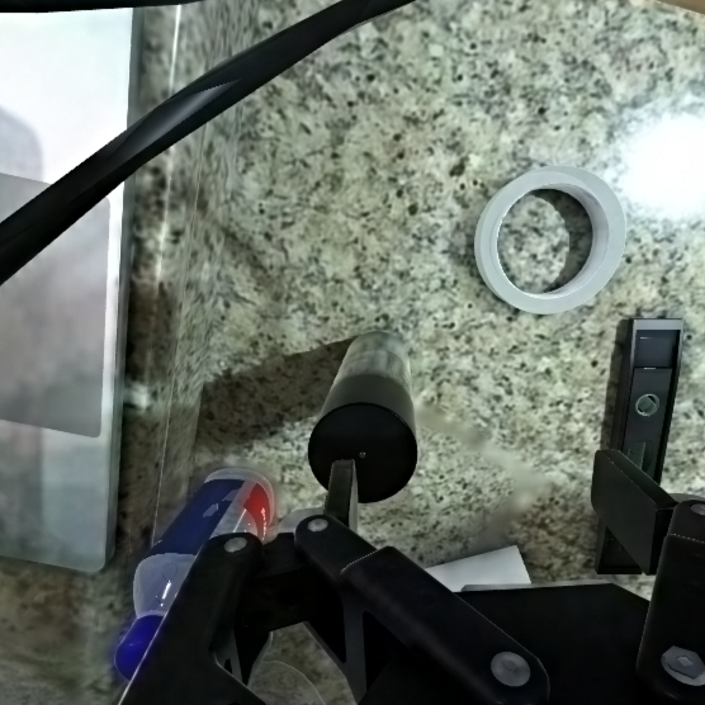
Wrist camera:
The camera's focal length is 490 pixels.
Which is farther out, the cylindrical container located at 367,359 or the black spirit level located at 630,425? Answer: The black spirit level.
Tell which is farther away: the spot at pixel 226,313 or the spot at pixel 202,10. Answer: The spot at pixel 226,313.
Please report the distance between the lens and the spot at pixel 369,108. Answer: 35.2 centimeters.
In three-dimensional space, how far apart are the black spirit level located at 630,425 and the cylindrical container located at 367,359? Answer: 23.1 centimeters.
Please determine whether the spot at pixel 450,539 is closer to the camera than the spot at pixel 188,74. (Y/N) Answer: N.
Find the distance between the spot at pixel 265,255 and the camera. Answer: 38.2 centimeters.
